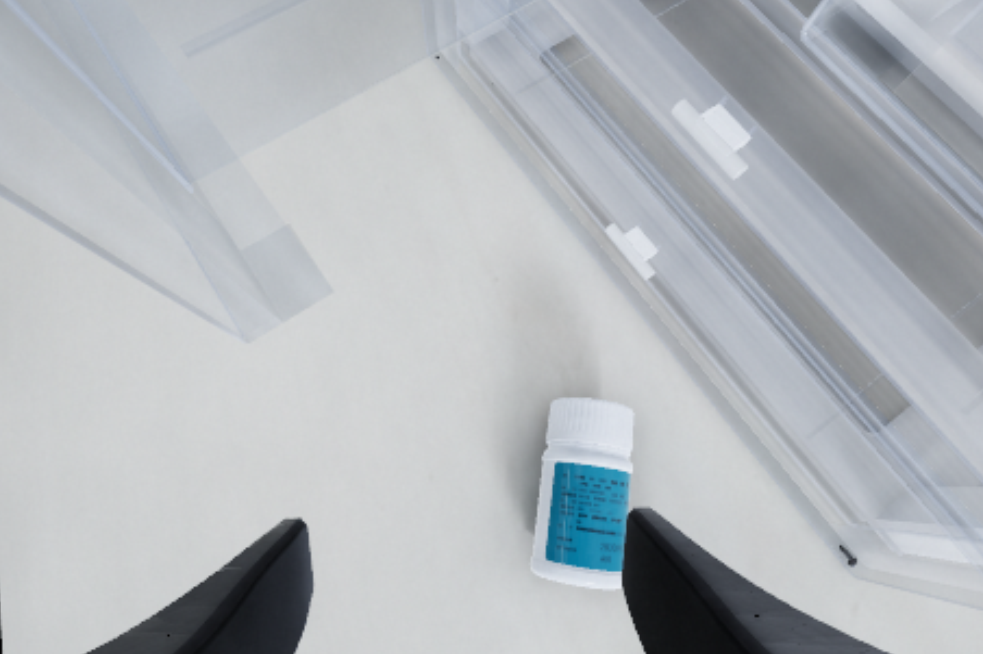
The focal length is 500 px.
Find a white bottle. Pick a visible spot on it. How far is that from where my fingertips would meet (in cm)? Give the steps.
Where the fingertips would meet: at (469, 546), depth ≈ 11.9 cm
White bottle: at (581, 516), depth ≈ 18.9 cm
Ahead = object depth − fingertip depth = 18.9 − 11.9 = 7.0 cm
Right of the fingertips ≈ 4.0 cm
Down from the fingertips ≈ 1.7 cm
Total distance = √(ahead² + right² + down²) = √(7.0² + 4.0² + 1.7²) = 8.2 cm
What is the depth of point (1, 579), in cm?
21.2
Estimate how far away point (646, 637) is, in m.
0.105
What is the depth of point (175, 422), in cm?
23.1
